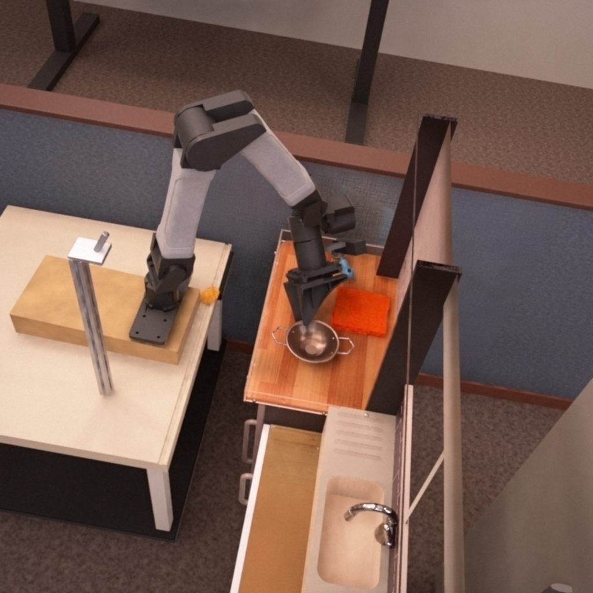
**Length of the straight line joining point (257, 46) and the silver metal container @ (314, 342)?
A) 3.78 metres
B) 2.00 metres**
B

**Is point (257, 46) nearer to the camera than point (586, 198), or the other way round?
A) point (586, 198)
B) point (257, 46)**
A

**What distance separates the orange towel @ (351, 312) from point (93, 151)?
A) 0.63 metres
B) 0.30 metres
C) 1.33 metres
D) 0.14 metres**
A

